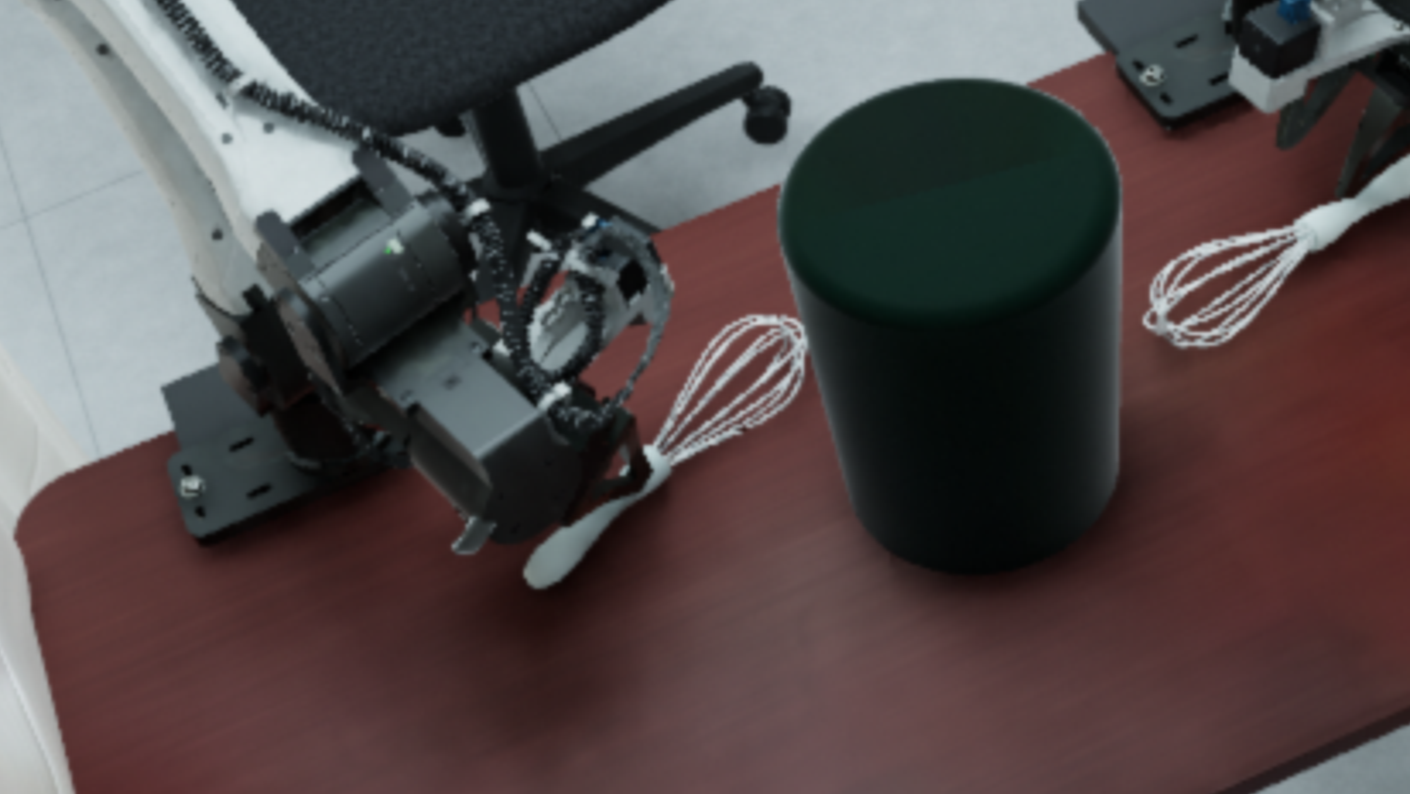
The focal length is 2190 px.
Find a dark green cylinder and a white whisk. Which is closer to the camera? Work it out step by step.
Dark green cylinder: at (1007, 402), depth ≈ 103.6 cm
White whisk: at (545, 559), depth ≈ 118.5 cm
Comparison: 103.6 < 118.5
Closer to the camera: dark green cylinder
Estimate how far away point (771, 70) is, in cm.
252.3
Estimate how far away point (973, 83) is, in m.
1.066
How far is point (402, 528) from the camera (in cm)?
123.8
